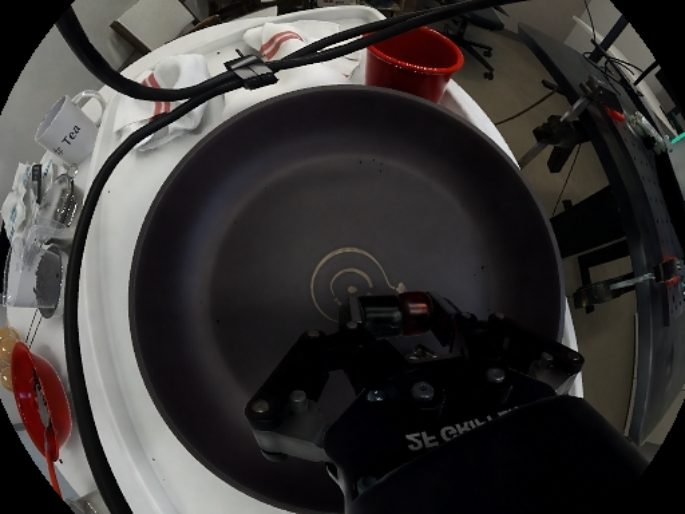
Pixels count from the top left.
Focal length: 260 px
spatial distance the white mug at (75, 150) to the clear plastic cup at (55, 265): 182 millimeters
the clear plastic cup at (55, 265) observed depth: 164 millimeters
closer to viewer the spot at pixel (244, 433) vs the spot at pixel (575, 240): the spot at pixel (244, 433)
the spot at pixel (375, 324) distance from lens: 145 millimeters
